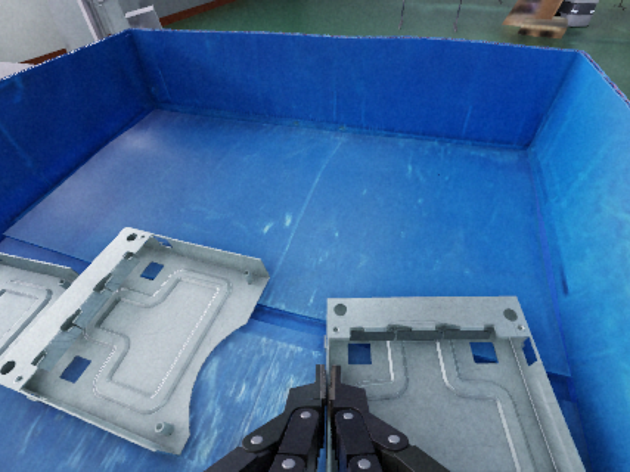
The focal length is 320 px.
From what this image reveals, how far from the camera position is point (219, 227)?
0.890 feet

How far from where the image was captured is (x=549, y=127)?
0.901 feet

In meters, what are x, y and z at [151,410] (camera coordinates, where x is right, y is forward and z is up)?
(-0.091, 0.183, -0.097)

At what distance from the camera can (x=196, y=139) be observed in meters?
0.369

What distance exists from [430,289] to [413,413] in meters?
0.079

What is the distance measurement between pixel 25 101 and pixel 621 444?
1.610ft

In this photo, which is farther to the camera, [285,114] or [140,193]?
[285,114]

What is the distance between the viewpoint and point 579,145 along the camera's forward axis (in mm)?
229

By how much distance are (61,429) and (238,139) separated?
285 mm

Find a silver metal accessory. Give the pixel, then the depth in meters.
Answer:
(148, 348), 0.208 meters

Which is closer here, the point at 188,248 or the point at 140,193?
the point at 188,248

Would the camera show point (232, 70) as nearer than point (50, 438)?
No

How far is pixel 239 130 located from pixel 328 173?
14.0cm

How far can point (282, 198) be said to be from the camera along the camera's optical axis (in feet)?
0.940

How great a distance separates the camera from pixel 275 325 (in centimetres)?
21.6

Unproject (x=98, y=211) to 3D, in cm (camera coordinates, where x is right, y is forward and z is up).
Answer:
(-19.6, 30.1, 2.2)

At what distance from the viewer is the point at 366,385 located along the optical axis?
0.177m

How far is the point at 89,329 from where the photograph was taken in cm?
22.0
